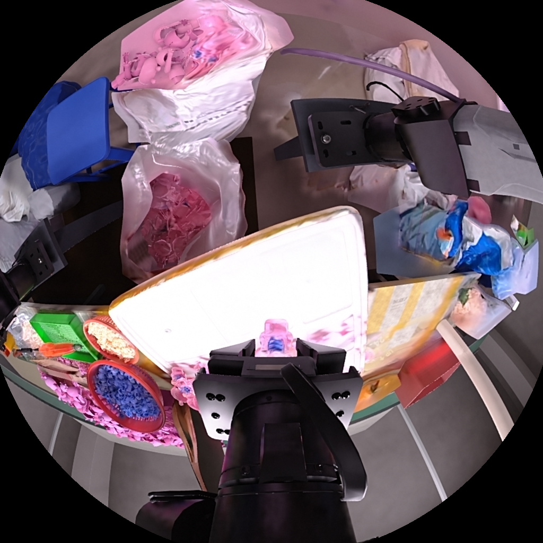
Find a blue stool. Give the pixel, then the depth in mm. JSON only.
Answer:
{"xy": [96, 146], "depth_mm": 304}

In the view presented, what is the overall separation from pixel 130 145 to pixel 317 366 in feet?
3.393

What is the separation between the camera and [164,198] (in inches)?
18.60

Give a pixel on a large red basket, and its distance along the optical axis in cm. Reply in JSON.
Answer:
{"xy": [156, 427], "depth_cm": 32.7}

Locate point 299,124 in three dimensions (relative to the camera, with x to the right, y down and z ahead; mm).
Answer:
(35, -185, 200)

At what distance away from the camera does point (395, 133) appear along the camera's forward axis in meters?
0.139

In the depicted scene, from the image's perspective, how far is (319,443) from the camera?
0.208 ft

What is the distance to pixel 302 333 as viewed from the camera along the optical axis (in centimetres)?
34.4

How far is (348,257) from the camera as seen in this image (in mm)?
279

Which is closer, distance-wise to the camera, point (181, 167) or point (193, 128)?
point (193, 128)

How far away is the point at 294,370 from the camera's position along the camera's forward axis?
0.069 metres

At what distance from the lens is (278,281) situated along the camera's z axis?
0.917 ft

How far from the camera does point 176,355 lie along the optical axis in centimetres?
33.5

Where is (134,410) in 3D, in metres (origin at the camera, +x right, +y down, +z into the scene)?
(-0.353, 0.359, 0.334)

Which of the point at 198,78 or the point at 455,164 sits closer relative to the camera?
the point at 455,164

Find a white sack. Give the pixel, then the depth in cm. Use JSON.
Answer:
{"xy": [191, 95], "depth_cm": 21.3}

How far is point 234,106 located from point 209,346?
18.24 inches

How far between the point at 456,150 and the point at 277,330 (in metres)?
0.221

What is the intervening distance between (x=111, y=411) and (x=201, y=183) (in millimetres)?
657

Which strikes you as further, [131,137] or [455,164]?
[131,137]
